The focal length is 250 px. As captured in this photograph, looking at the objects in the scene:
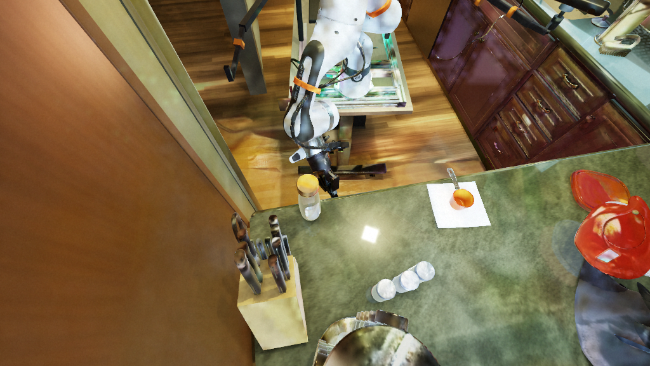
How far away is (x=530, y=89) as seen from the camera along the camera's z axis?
1436 millimetres

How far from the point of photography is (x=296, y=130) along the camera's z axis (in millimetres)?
669

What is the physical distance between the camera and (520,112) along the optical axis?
1512mm

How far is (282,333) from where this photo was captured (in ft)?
1.749

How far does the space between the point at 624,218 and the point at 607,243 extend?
82 mm

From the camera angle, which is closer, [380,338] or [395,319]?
[380,338]

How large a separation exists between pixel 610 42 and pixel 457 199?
3.857 feet

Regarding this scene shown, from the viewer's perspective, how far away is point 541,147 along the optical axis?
4.656 feet

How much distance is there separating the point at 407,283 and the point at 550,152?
4.379 ft

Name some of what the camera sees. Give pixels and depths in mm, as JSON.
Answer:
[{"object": "sink door", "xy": [473, 98], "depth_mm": 1839}, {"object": "small measuring cup", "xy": [465, 197], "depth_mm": 759}, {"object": "narrow drawer", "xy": [532, 100], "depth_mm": 1434}, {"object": "wooden knife block", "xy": [261, 281], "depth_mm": 467}]

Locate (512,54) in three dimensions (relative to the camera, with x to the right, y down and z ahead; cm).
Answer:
(110.6, -75.8, 147.5)

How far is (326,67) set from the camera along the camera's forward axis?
597 mm

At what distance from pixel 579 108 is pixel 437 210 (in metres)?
1.083

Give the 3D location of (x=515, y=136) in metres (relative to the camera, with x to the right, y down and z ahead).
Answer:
(1.201, -0.294, 1.575)

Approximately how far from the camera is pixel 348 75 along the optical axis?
3.485ft

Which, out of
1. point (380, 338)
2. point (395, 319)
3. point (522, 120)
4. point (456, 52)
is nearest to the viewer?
point (380, 338)

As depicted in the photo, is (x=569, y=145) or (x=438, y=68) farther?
(x=438, y=68)

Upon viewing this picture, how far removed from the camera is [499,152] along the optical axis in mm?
1721
